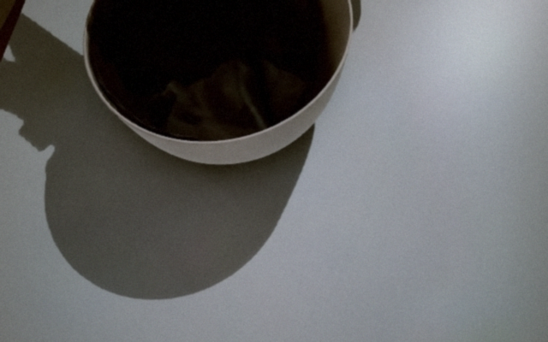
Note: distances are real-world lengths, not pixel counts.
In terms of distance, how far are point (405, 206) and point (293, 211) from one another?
0.089 meters

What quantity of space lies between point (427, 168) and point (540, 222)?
0.092m

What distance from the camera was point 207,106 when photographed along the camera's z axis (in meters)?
0.422

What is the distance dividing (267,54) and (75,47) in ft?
0.630

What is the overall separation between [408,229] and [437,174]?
53 mm

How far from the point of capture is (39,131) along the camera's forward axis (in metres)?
0.446

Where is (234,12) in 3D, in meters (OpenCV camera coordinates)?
(-0.037, -0.146, 0.457)

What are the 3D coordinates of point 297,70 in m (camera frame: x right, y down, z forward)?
(0.020, -0.083, 0.413)

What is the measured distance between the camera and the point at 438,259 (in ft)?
1.234

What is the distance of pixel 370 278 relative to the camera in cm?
37.5

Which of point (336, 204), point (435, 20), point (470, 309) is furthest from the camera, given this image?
point (435, 20)

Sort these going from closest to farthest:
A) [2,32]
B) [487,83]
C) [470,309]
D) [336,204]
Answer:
[470,309], [336,204], [487,83], [2,32]

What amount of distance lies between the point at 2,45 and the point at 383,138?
133.5 centimetres

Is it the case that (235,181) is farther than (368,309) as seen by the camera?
Yes

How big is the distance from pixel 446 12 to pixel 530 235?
0.216 metres

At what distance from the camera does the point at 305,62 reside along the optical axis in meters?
0.414

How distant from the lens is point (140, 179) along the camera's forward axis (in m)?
0.420

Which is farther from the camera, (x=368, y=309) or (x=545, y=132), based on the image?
(x=545, y=132)

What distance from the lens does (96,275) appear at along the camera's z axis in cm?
39.2

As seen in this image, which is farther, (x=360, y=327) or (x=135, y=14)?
(x=135, y=14)

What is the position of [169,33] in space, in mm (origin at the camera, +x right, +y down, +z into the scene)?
(-95, -124, 450)

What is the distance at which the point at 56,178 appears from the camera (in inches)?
16.82

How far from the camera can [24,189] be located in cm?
42.6
